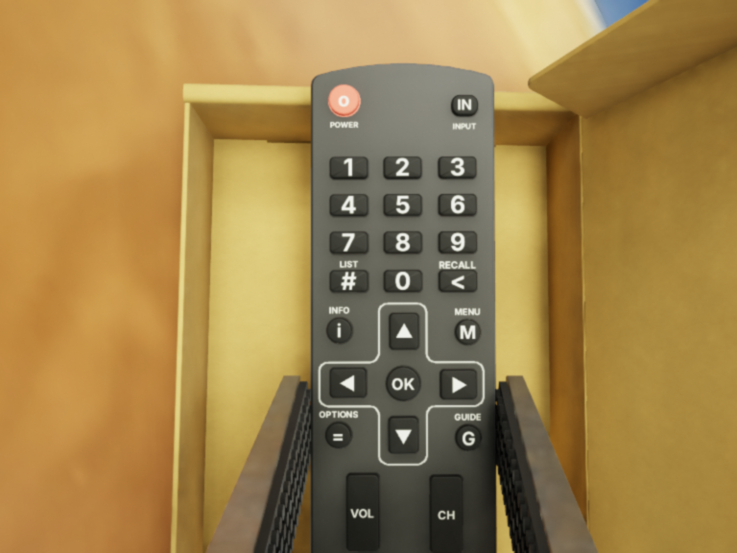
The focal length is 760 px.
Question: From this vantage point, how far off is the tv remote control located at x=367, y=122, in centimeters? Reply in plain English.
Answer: 20.0 cm from the camera.

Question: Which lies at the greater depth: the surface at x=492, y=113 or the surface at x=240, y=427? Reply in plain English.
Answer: That's the surface at x=240, y=427.

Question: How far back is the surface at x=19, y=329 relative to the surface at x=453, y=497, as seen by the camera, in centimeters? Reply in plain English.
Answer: Around 6.7 cm, I think.

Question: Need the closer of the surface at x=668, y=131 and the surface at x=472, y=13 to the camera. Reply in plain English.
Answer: It looks like the surface at x=668, y=131 is nearer.

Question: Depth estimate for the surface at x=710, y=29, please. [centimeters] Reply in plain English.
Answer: Roughly 15.9 cm.

